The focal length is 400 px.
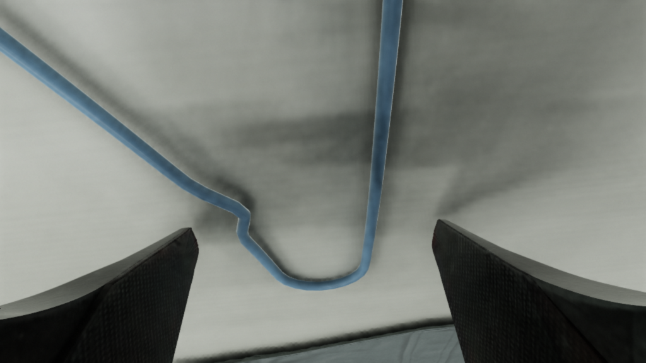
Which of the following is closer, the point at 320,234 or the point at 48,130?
the point at 48,130

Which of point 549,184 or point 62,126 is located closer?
point 62,126

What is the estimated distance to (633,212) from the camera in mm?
161

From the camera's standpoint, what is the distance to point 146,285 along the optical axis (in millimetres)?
109

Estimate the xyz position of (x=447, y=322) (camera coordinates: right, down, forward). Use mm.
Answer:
(73, 83, 237)

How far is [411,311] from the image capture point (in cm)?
22.2

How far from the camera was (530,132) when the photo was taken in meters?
0.126

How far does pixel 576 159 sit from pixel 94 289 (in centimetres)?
14.7

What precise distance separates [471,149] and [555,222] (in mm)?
63

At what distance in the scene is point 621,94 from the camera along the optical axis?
4.59 inches

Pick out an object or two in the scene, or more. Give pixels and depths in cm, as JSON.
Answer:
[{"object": "empty blue hanger", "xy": [133, 142], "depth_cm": 11.2}]

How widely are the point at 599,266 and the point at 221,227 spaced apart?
0.177 m

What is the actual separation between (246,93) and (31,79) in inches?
2.18

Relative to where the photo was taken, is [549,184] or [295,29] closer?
[295,29]

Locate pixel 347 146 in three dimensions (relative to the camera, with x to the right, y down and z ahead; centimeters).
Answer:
(0.8, -1.1, 12.7)

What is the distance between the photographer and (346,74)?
108 mm

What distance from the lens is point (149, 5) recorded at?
92 millimetres

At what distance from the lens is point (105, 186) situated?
0.448ft
